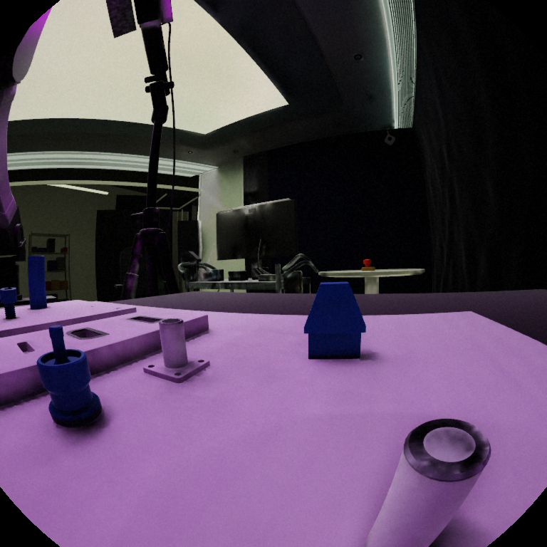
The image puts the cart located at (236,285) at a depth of 43 in.
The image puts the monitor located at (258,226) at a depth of 53 in.
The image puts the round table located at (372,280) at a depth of 51 in.
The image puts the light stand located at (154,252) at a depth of 17 in.
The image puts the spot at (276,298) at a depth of 12 in.
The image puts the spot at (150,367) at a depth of 3 in.
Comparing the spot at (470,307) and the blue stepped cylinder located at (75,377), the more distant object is the spot at (470,307).
